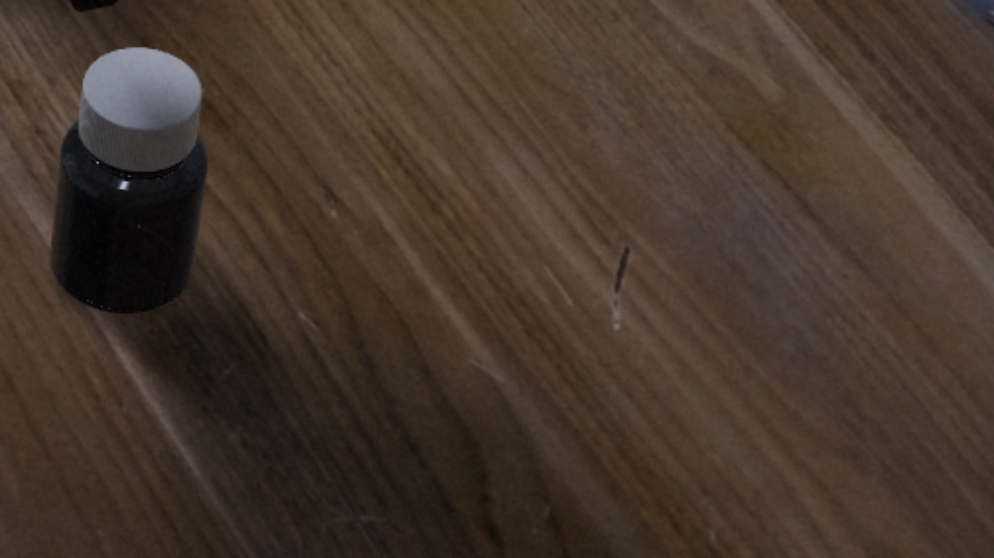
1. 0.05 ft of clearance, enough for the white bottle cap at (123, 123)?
No
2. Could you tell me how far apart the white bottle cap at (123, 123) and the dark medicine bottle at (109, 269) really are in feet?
Around 0.2 ft
